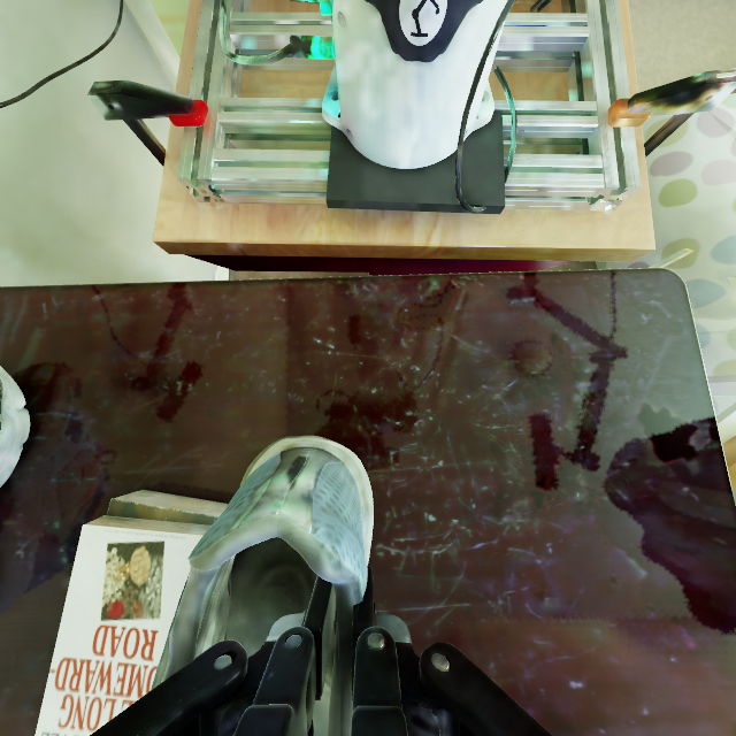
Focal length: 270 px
### Depth reading at the thick book seen at (147, 507)? Roughly is fine. Tell me briefly.
It's 9 inches away.

### Report the depth value at the point at (281, 266). Roughly is fine. Tell me briefly.
About 16 inches from the camera.

### Is the point at (449, 82) or is the point at (666, 332) the farther one from the camera? Tell me briefly.
My answer is the point at (666, 332).

### Quick one: depth of the point at (590, 607)? Roughly is fine. Tell me briefly.
It's roughly 10 inches from the lens.

### Between the point at (666, 332) and the thick book seen at (147, 507), what's the distance? Roughly is fine. Tell me briefly.
They're about 21 inches apart.

### Report the point-to-point distance between the point at (449, 82) and the point at (604, 707). Roughly is fine. Tell me briefly.
Estimated: 22 inches.

